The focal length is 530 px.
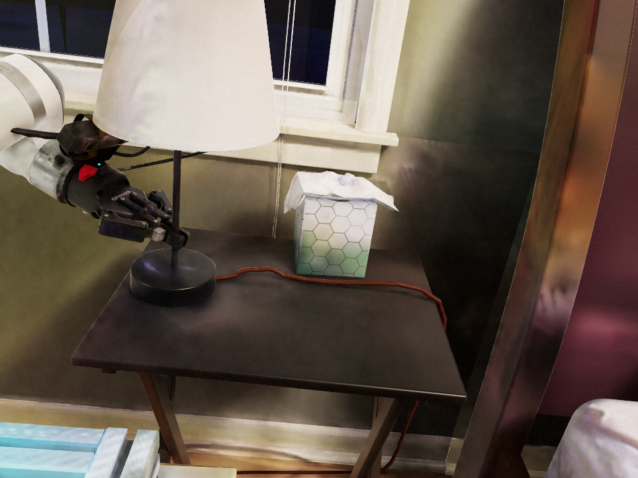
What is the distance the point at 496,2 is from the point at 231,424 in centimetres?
107.4

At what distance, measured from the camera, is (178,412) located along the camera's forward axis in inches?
50.36

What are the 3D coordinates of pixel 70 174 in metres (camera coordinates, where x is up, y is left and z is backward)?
(0.087, 0.337, -0.711)

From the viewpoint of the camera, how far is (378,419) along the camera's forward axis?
78.1 centimetres

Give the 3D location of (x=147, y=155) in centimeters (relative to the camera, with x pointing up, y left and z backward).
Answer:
(15.8, 32.5, -99.3)

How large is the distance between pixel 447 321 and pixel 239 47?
2.614ft

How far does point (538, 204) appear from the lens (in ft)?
2.520

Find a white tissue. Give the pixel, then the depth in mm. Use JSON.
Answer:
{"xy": [331, 188], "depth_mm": 800}

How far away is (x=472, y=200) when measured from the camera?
1037 millimetres

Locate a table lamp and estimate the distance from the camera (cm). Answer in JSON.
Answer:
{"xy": [190, 84], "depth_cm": 56.7}

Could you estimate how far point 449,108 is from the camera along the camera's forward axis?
95.7 cm

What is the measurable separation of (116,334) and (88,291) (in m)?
0.534

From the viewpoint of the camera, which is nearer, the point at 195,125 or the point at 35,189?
the point at 195,125

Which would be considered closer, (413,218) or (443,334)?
(443,334)

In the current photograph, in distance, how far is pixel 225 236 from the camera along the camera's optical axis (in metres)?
0.923

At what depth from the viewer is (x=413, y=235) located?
1070 millimetres

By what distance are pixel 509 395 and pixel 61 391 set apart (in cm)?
101.2

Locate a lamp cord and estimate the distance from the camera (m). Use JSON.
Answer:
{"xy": [314, 280], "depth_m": 0.806}

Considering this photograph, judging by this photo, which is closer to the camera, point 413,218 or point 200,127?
point 200,127

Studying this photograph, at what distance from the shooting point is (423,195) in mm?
1031
